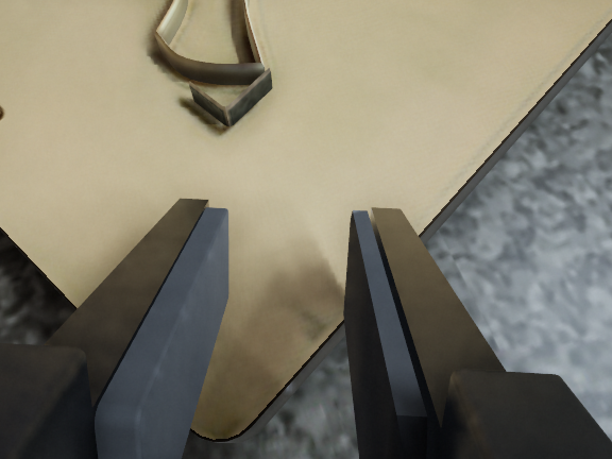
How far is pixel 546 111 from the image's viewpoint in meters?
0.125

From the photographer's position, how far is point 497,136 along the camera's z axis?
99 millimetres

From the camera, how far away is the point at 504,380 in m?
0.032

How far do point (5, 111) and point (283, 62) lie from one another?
0.054 meters

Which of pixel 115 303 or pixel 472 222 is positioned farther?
pixel 472 222

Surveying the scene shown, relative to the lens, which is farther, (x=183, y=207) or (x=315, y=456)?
(x=315, y=456)

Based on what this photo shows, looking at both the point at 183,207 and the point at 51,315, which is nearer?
the point at 183,207

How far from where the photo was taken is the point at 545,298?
109 millimetres

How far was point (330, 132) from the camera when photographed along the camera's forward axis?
0.326ft

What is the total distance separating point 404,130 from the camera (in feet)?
0.326

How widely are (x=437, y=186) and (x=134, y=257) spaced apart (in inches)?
2.26

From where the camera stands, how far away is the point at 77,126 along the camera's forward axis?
0.327 feet

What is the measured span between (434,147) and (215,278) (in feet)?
0.170

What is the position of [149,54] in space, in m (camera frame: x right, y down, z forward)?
(-0.031, -0.035, 0.106)

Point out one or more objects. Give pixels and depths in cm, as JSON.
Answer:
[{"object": "bent metal strip", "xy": [238, 106], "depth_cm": 9.7}]

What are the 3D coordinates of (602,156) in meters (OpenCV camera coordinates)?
(0.065, -0.016, 0.120)

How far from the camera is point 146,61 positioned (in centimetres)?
10.5
